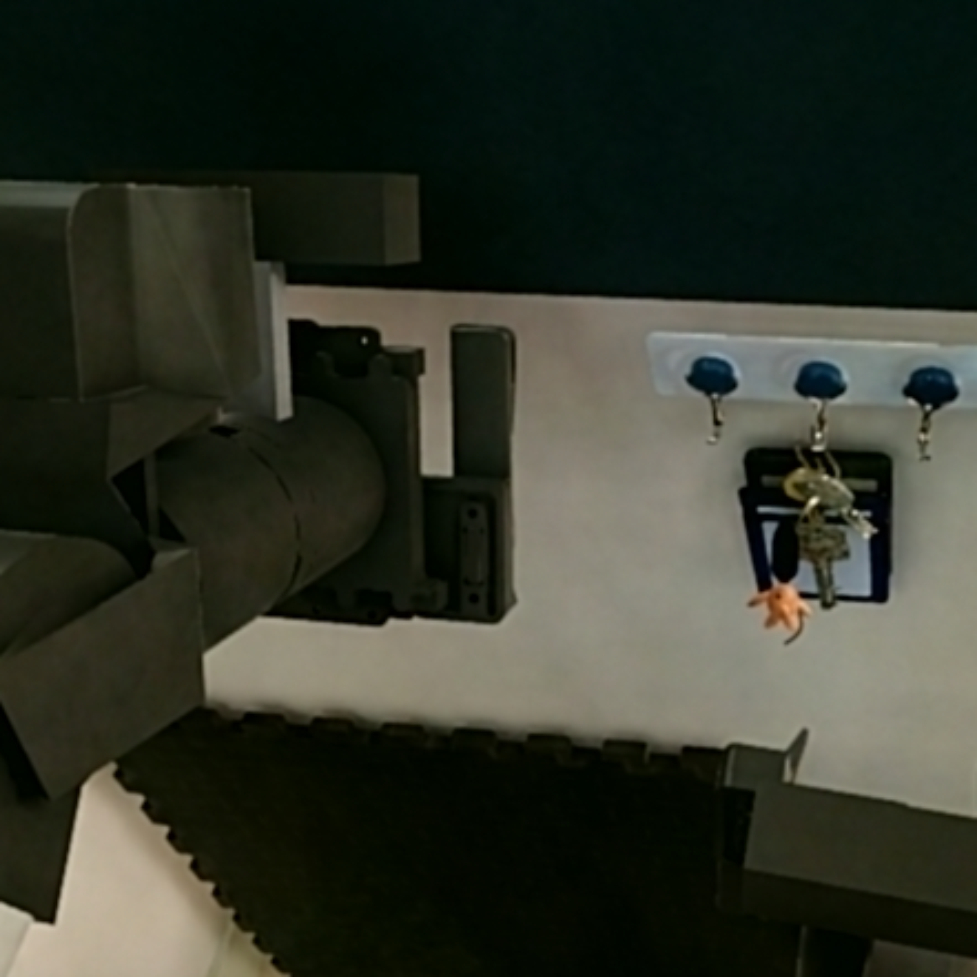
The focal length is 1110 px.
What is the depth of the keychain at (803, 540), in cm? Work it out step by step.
Actual size ≈ 7.0 cm
Endpoints: (748, 545), (890, 533)
Size in pixels = sqrt((890 - 748)^2 + (545 - 533)^2) = 143 px
Distance = focal length * actual size / size in pixels = 1110 * 7.0 / 143 = 54.3 cm
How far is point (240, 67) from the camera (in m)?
0.37
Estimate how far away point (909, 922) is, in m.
0.28
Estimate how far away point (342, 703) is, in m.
0.89
